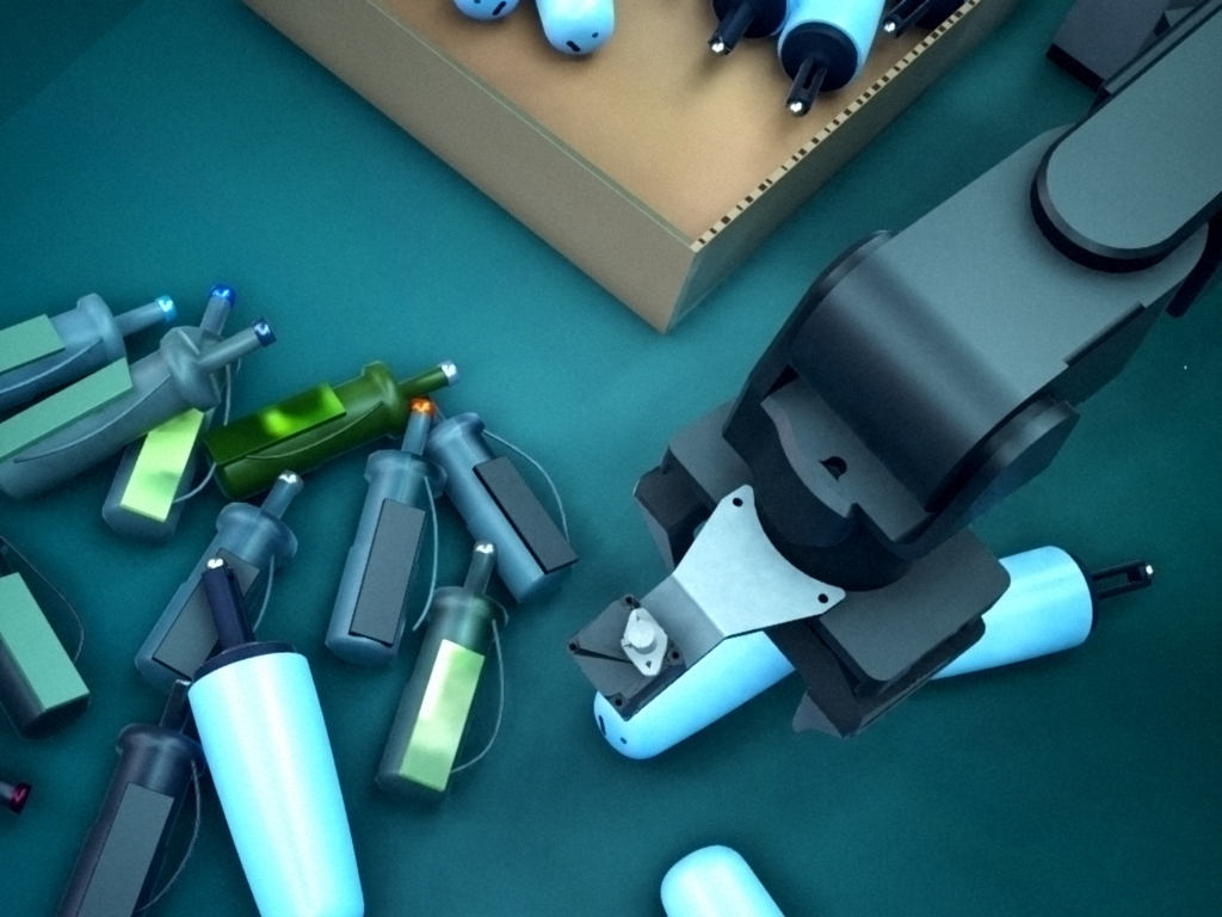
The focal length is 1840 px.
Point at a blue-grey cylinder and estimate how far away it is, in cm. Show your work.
Position in the image: (504, 502)
Opposite edges: (450, 417), (563, 582)
Size in the image = sqrt((563 - 450)^2 + (582 - 417)^2) = 200 px
Physical size ≈ 7.4 cm
Distance from the camera = focal length * physical size / size in the image = 1840 * 7.4 / 200 = 68.1 cm
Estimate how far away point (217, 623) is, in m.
0.614
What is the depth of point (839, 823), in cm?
66.4
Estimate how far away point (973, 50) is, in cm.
90.7
